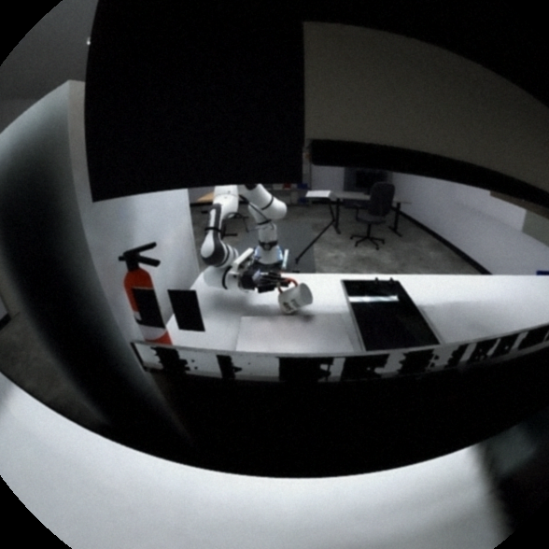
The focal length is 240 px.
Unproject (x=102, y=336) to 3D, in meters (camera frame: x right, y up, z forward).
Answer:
(-0.595, -0.215, 0.665)

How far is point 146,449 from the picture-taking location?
3.448ft

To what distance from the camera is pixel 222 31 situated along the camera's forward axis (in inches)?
9.79

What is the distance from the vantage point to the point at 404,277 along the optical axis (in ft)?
3.603

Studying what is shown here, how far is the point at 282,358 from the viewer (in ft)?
1.866

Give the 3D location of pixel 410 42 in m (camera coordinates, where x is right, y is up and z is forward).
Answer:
(0.230, 0.402, 0.226)

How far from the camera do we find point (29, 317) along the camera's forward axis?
695 millimetres

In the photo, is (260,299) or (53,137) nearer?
(53,137)

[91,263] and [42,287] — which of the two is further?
[42,287]

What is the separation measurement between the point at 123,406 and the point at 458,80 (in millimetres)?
1647

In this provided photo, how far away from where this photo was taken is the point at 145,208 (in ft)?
2.538

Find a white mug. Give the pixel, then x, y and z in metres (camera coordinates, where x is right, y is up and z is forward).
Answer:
(289, 297), at (0.053, -0.080, 0.832)

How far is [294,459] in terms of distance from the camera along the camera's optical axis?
99.9cm

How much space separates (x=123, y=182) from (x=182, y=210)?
74.5 centimetres

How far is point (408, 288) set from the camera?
101.0cm

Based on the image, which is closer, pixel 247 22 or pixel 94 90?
pixel 247 22

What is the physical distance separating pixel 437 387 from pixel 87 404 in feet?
6.182

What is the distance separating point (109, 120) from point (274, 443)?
1200 millimetres
